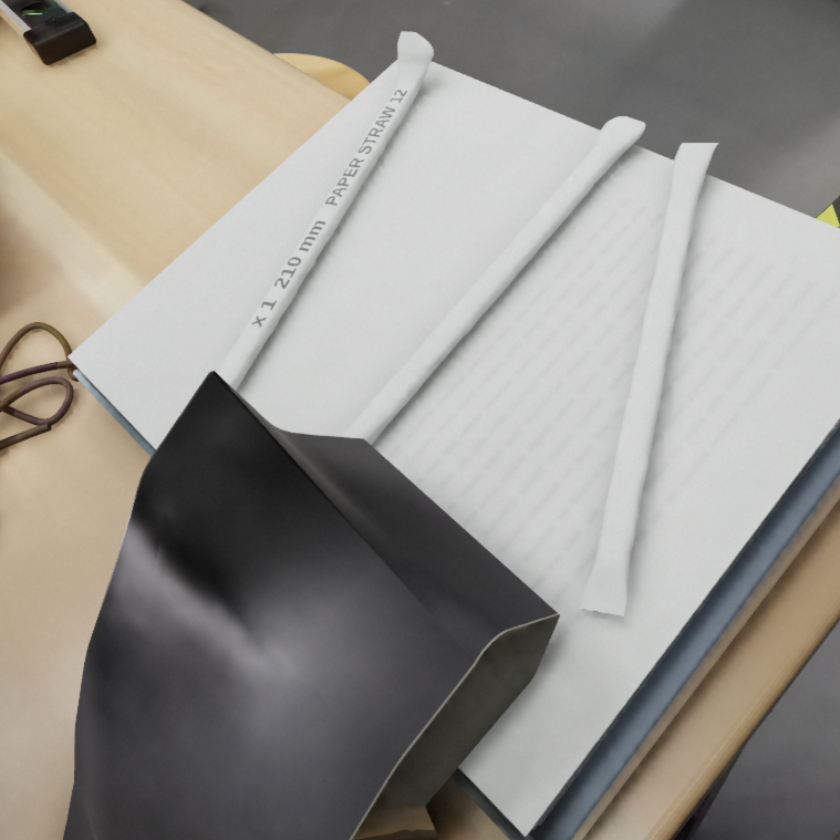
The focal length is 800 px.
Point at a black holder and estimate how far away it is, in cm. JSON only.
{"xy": [282, 692], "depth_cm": 18.8}
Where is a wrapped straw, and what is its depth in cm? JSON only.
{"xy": [389, 403], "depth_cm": 28.5}
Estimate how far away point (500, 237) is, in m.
0.323
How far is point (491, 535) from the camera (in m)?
0.257
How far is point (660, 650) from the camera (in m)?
0.227
